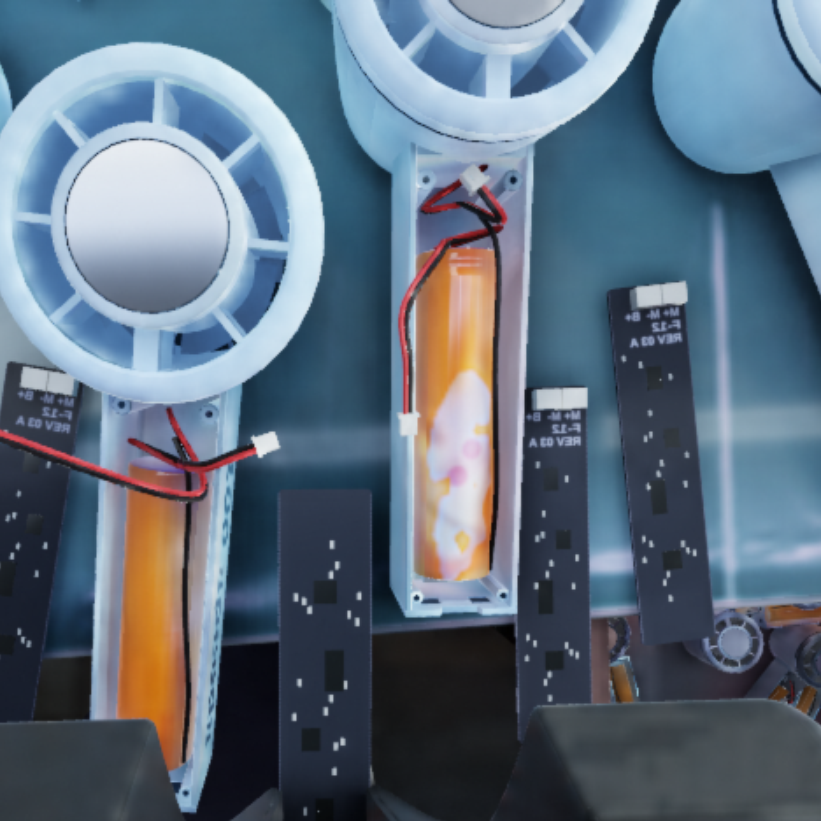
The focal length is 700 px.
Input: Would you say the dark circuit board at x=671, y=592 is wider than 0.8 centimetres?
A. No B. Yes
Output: B
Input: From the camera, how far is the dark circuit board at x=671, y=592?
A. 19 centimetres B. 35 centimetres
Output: A
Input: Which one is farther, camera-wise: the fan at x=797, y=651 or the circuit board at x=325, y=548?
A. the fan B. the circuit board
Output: A
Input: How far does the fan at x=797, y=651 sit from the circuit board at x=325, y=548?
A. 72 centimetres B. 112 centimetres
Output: A
